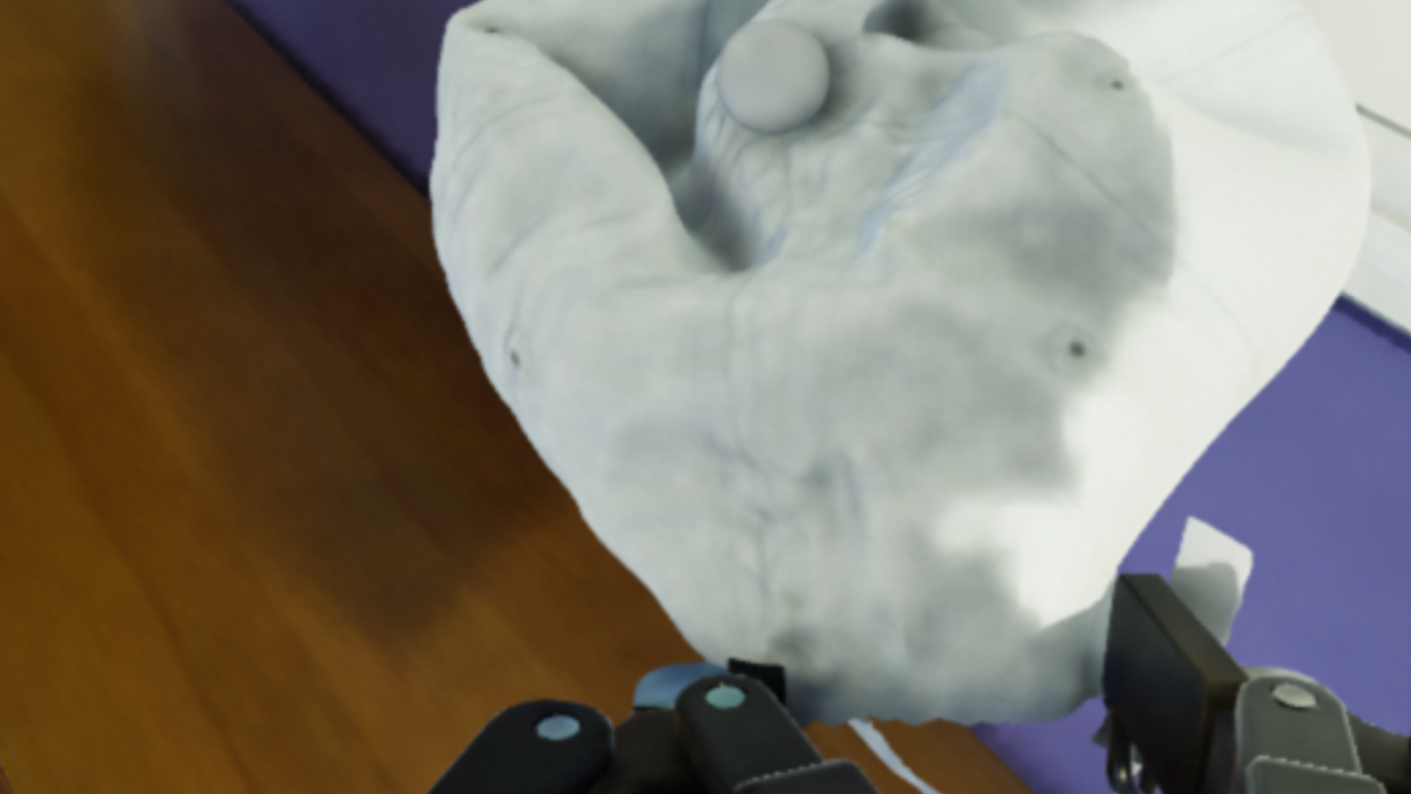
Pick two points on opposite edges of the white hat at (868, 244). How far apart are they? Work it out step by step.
Actual size ≈ 12.7 cm
Edge pixels: (438, 87), (1259, 388)
Apparent size = √((1259 - 438)² + (388 - 87)²) = 874 px
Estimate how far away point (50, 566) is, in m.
0.514
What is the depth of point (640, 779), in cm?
11.4
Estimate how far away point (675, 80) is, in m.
0.178
